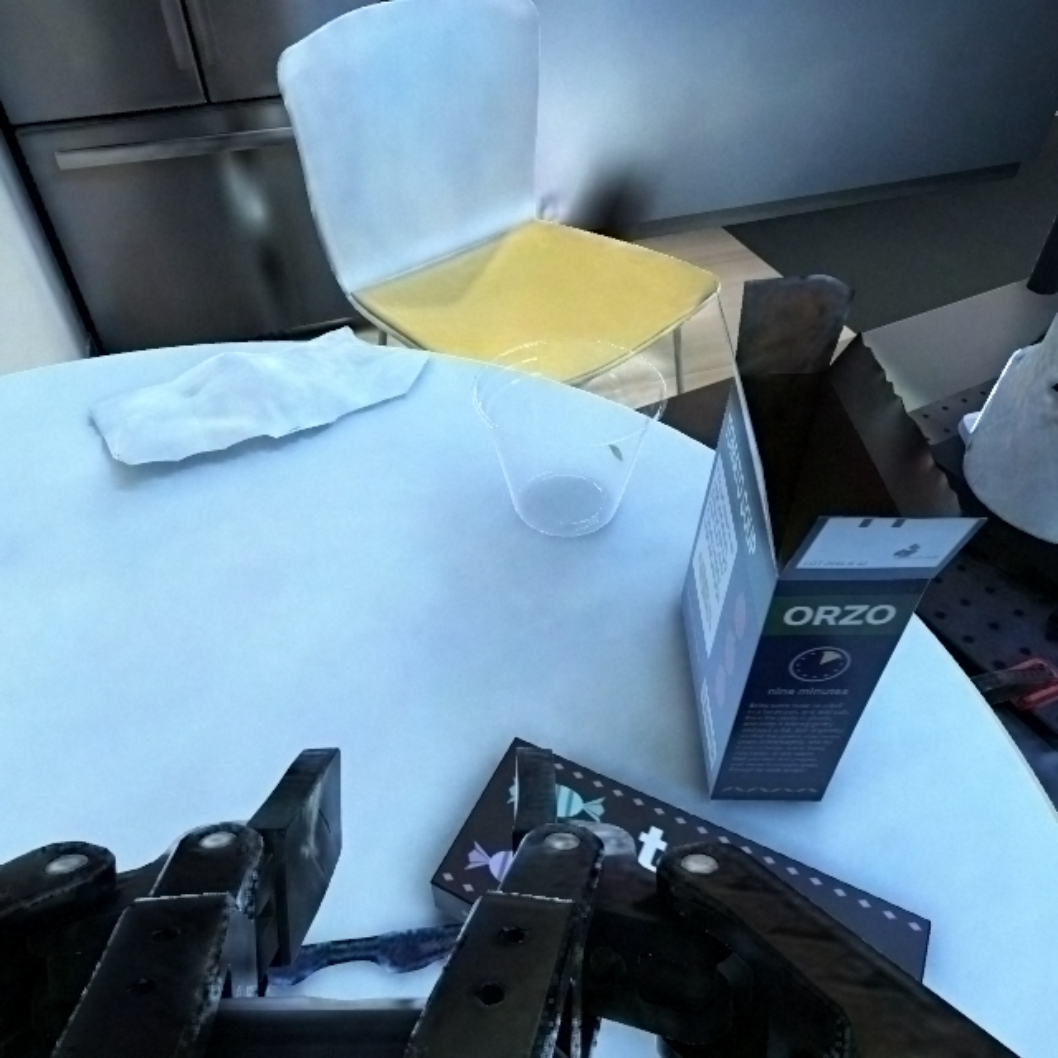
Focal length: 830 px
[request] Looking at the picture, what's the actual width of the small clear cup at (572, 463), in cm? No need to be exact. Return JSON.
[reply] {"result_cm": 9}
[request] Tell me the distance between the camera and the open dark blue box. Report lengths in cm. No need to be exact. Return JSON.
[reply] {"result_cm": 32}
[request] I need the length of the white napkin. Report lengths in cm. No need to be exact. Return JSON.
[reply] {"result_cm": 21}
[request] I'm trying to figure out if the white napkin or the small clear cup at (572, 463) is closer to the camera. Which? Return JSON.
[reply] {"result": "small clear cup"}
